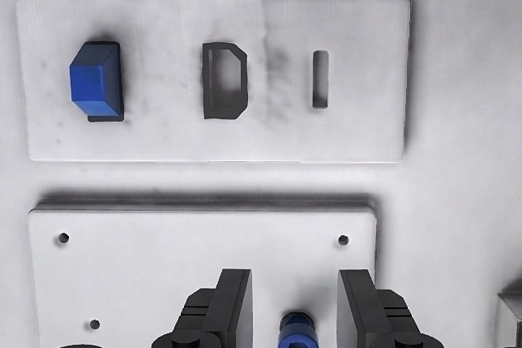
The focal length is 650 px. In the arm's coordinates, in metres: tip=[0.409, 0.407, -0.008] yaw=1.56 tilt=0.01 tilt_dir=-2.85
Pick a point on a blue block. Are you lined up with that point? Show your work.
Blue block: at (90, 84)
Spot straight below the gripper: (294, 243)
Gap right in the image: about -0.058 m
Gap up in the image: about 0.051 m
Image right, in the arm's axes = (cos(yaw), sin(yaw)) = (cos(1.56), sin(1.56)) = (0.011, 1.000)
Image up, in the arm's axes = (-sin(yaw), cos(yaw)) = (-1.000, 0.011)
Move = gap right * image right + gap up * image up = -0.058 * (0.011, 1.000) + 0.051 * (-1.000, 0.011) = (-0.052, -0.057) m
New position = tip + move = (0.409, 0.407) + (-0.052, -0.057) = (0.357, 0.350) m
Distance to move = sqrt((-0.052)^2 + (-0.057)^2) = 0.077 m
Lined up (within 0.02 m)? 0.077 >= 0.02, so no
